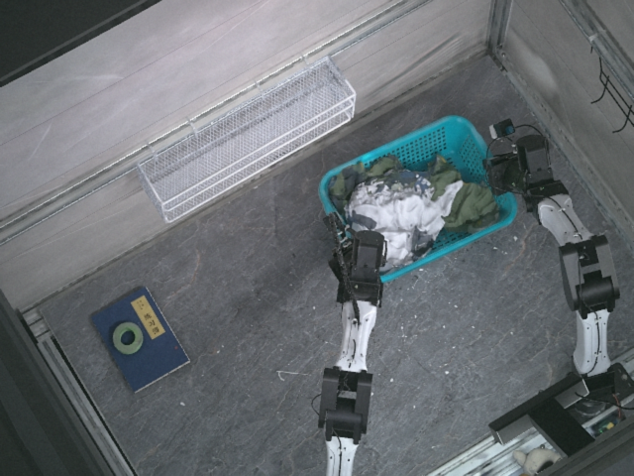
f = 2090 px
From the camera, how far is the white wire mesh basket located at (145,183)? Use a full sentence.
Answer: From where the picture was taken, the white wire mesh basket located at (145,183) is about 3.99 m away.
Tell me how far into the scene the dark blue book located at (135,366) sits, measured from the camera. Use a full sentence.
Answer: Seen from the camera, the dark blue book located at (135,366) lies at a depth of 4.23 m.
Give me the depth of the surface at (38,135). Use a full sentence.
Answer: The surface at (38,135) is at a depth of 3.67 m.
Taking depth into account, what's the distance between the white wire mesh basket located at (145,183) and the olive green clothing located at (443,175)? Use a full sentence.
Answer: The actual distance between the white wire mesh basket located at (145,183) and the olive green clothing located at (443,175) is close to 0.68 m.
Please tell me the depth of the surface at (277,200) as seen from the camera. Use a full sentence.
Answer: The estimated depth of the surface at (277,200) from the camera is 4.37 m.
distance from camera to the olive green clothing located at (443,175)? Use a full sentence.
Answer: The depth of the olive green clothing located at (443,175) is 4.33 m.
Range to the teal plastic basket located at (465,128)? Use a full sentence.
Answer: The distance between the camera and the teal plastic basket located at (465,128) comes out to 4.33 m.
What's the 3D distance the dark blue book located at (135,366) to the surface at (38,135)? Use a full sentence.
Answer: A string stretched from the dark blue book located at (135,366) to the surface at (38,135) would measure 0.72 m.
